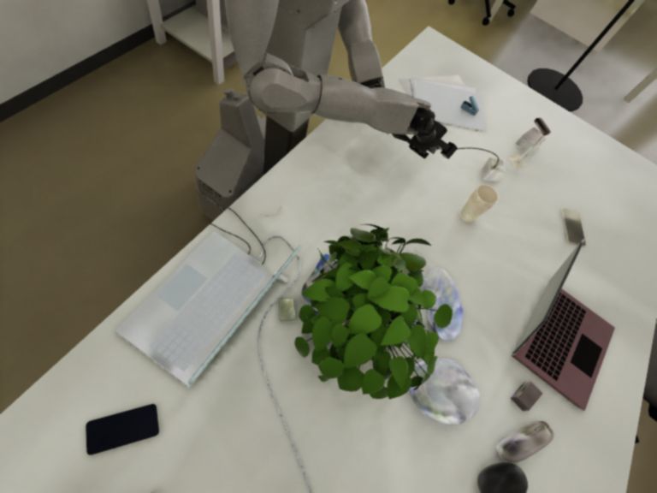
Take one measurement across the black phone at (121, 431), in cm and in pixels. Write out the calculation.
True size ≈ 7.2 cm
Edges: (117, 413), (125, 444)
Apparent size = √((125 - 117)² + (444 - 413)²) = 32 px
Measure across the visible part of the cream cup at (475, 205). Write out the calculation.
True size ≈ 14.2 cm
Edges: (462, 219), (493, 188)
Apparent size = √((493 - 462)² + (219 - 188)²) = 44 px
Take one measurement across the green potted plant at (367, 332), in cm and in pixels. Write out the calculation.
True size ≈ 40.5 cm
Edges: (348, 391), (400, 237)
Apparent size = √((400 - 348)² + (391 - 237)²) = 163 px
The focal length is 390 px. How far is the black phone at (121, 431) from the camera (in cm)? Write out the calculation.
Distance = focal length · true size / apparent size = 390 · 7.2 / 32 = 87.8 cm
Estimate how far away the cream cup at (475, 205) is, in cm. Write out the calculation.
Distance = focal length · true size / apparent size = 390 · 14.2 / 44 = 125.9 cm
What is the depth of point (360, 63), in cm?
124.6
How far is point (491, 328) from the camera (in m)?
1.195
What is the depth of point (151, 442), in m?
0.903
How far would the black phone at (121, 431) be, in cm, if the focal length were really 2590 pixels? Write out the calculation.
Distance = focal length · true size / apparent size = 2590 · 7.2 / 32 = 582.8 cm
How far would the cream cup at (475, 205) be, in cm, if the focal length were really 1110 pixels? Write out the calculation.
Distance = focal length · true size / apparent size = 1110 · 14.2 / 44 = 358.2 cm
